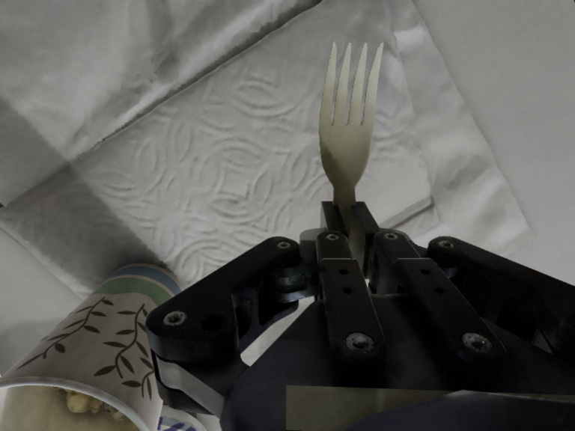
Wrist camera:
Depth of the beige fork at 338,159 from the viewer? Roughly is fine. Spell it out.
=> sixteen centimetres
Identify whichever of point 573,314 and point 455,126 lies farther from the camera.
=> point 455,126
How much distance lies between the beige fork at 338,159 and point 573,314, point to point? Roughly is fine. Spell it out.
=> ten centimetres
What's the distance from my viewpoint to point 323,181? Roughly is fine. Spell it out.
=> twenty-two centimetres
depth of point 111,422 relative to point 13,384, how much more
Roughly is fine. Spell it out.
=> seven centimetres
